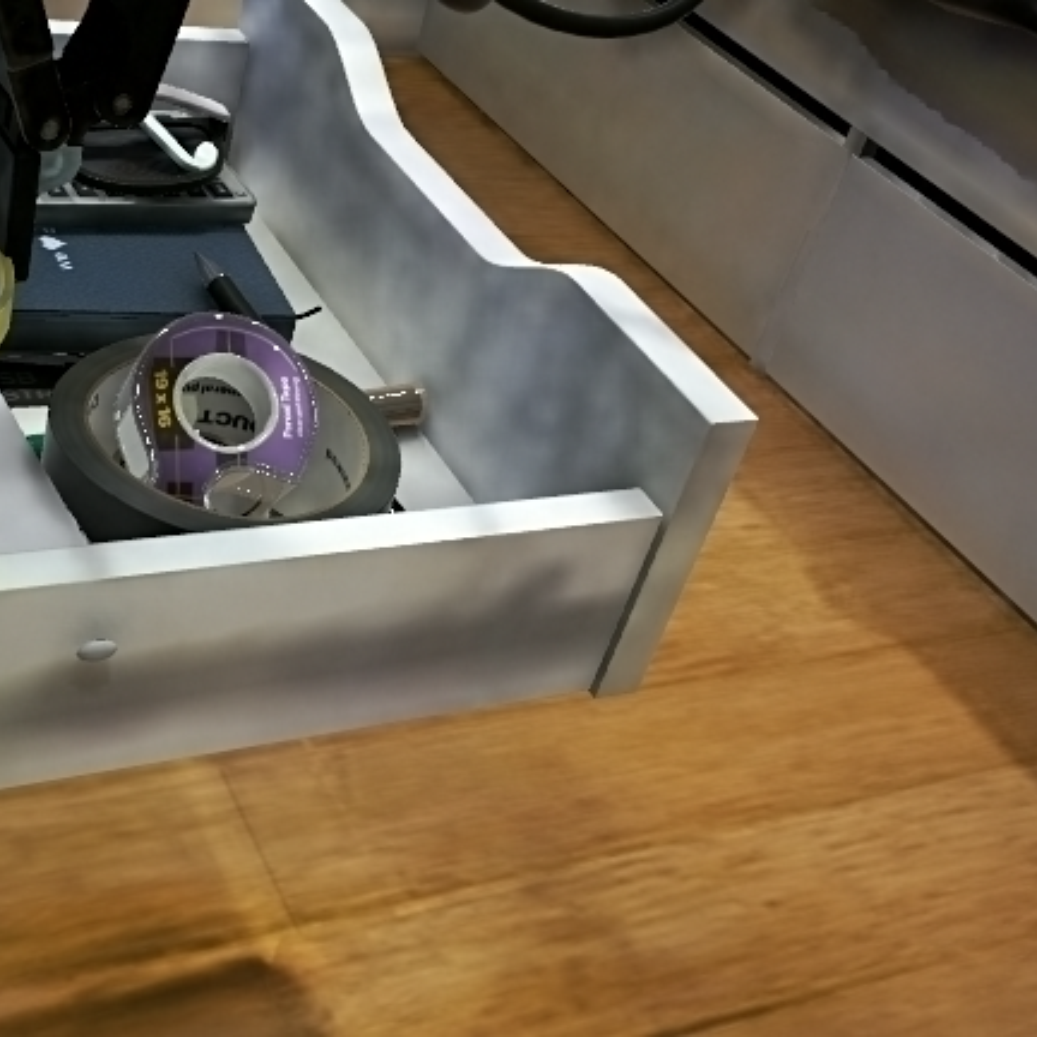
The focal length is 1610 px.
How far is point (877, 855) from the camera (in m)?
1.157
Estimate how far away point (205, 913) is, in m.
0.996
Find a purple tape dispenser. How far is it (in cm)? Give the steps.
Location: (262, 462)
Opposite edges: (125, 379), (314, 442)
Span in pixels = sqrt((314 - 125)**2 + (442 - 379)**2) = 199 px
Actual span ~ 5.5 cm
Distance from the camera = focal length * actual span / span in pixels = 1610 * 5.5 / 199 = 44.5 cm
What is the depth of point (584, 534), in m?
0.429
